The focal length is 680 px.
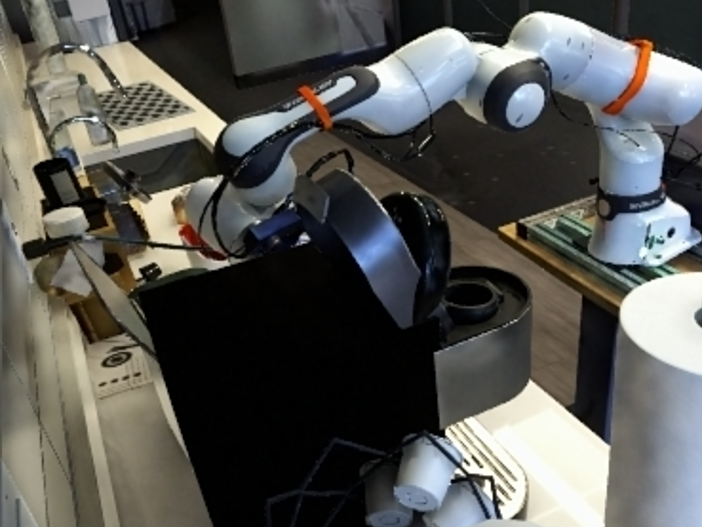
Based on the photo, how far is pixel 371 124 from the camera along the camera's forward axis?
1.022 meters

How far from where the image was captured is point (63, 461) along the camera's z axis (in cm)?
75.4

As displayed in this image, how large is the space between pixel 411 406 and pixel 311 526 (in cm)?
14.4

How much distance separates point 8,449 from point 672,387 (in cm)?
50.9

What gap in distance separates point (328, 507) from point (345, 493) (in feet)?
0.170

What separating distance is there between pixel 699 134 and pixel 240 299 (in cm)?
127.5

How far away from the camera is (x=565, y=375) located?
7.458ft

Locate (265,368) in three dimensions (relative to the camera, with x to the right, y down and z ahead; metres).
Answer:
(-0.067, 0.083, 0.524)

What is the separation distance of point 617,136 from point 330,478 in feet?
3.174

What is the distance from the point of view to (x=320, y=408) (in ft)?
1.793

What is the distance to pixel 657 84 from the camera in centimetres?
115.0

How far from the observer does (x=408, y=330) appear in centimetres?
54.9

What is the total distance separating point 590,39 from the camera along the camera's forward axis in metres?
1.108

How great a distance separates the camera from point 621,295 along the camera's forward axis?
1333mm

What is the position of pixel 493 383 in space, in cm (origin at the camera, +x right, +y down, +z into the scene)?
(13.1, 11.1, 61.7)

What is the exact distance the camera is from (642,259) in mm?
1345

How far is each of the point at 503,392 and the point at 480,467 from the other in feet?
0.633

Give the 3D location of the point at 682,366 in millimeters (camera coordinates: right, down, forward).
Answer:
(230, 72, 472)
